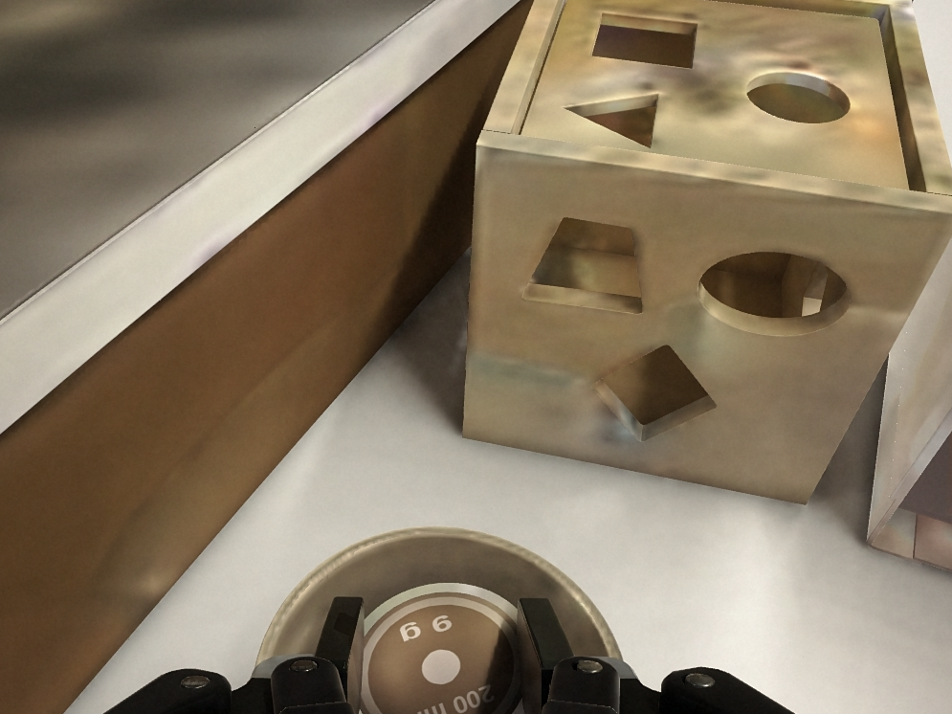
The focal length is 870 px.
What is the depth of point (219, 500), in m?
0.33
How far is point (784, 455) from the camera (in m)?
0.33
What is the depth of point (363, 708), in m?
0.20
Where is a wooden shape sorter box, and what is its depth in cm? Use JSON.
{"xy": [675, 349], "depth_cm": 30.7}
